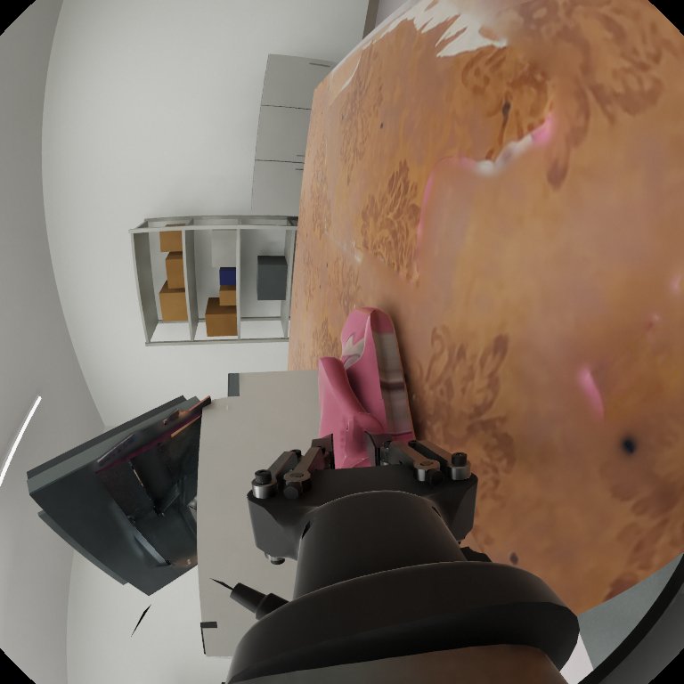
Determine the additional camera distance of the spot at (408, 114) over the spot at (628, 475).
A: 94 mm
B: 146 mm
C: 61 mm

B

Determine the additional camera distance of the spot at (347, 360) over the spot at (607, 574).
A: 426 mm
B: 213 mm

B

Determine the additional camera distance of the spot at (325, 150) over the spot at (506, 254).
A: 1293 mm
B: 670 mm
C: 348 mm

C

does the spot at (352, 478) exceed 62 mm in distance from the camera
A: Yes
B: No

A

